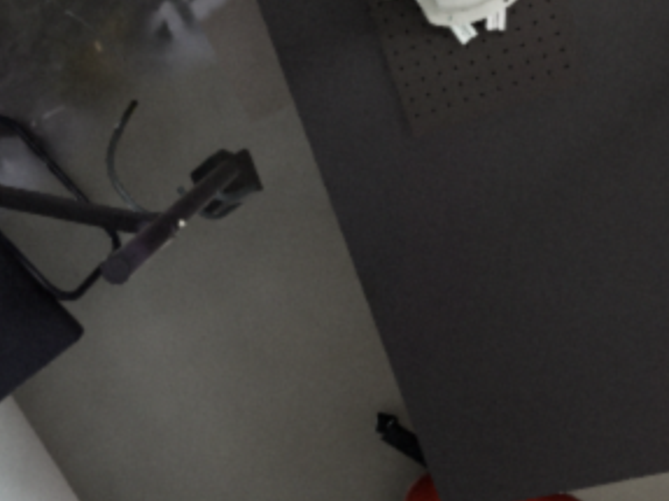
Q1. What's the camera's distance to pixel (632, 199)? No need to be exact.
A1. 47 inches

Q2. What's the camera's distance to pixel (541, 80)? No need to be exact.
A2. 44 inches

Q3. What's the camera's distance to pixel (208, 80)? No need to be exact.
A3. 78 inches

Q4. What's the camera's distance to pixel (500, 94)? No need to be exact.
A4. 45 inches

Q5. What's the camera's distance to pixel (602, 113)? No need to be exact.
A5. 45 inches

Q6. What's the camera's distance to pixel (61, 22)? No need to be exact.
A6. 77 inches

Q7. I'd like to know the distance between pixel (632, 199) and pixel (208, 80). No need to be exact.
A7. 46 inches

